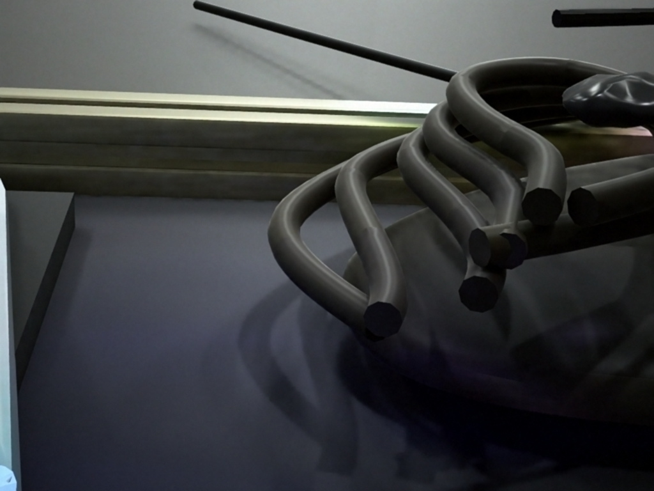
Q1. Which one's nearer, the surface at (564, 71) or the surface at (124, 61)?
A1. the surface at (564, 71)

Q2. Need to know the nearer one: the surface at (375, 7) or the surface at (216, 366).
A2. the surface at (216, 366)

Q3. Could you work out the distance between the surface at (124, 61) and the surface at (216, 366)? (in centimetres)
A3. roughly 40.2 centimeters

